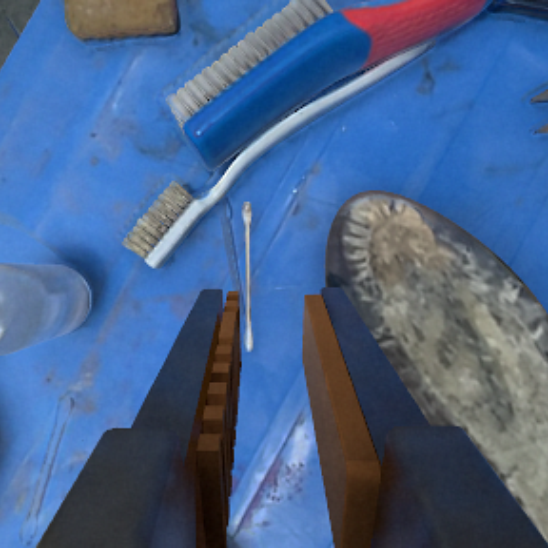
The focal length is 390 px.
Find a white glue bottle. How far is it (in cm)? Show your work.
Location: (37, 307)
Endpoints: (15, 262), (26, 348)
Size in pixels = √((26 - 15)² + (348 - 262)²) = 87 px
Real size ≈ 3.1 cm
Distance = focal length × real size / size in pixels = 390 × 3.1 / 87 = 13.9 cm
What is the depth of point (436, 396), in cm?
13.7
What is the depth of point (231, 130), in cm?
16.1
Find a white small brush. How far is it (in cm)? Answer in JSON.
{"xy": [181, 229], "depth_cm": 17.7}
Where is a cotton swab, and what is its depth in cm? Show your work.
Location: (248, 290)
Endpoints: (246, 202), (248, 351)
Size in pixels = √((248 - 246)² + (351 - 202)²) = 149 px
Real size ≈ 7.1 cm
Distance = focal length × real size / size in pixels = 390 × 7.1 / 149 = 18.6 cm
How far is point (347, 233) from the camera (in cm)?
15.7
